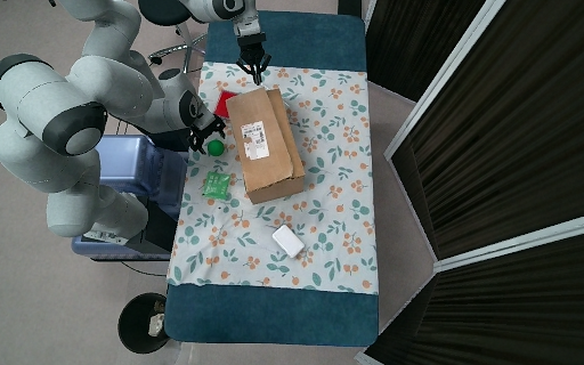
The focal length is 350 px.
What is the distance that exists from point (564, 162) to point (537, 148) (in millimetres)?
89

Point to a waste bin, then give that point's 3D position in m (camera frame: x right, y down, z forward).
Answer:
(146, 318), at (-0.754, 0.707, 1.798)

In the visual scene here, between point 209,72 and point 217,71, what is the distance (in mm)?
33

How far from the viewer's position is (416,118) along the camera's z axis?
1682 mm

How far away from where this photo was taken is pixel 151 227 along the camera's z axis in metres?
1.264

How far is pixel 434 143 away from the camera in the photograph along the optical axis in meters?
1.616

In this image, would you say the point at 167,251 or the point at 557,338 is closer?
the point at 557,338

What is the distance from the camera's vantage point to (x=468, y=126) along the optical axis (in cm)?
135.5

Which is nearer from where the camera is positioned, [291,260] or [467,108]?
[291,260]

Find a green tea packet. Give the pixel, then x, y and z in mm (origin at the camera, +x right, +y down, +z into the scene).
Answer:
[217,183], at (-275, 2, 1275)

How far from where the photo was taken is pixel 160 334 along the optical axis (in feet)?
5.860

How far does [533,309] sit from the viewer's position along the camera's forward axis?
87.3 centimetres

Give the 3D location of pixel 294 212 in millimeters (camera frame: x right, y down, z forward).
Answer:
(10, 109, 1254)

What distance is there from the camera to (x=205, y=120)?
1.093 metres

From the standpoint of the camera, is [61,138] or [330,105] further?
[330,105]

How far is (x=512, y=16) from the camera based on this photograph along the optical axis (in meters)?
1.025

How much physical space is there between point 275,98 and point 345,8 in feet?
5.463

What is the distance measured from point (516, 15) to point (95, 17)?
120.1 centimetres

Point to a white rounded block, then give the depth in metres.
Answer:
(286,240), 1.199 metres

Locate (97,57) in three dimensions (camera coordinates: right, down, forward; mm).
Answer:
(-379, -243, 676)

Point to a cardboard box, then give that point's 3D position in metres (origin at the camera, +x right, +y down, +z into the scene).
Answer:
[266,139], at (-0.085, -0.142, 1.154)
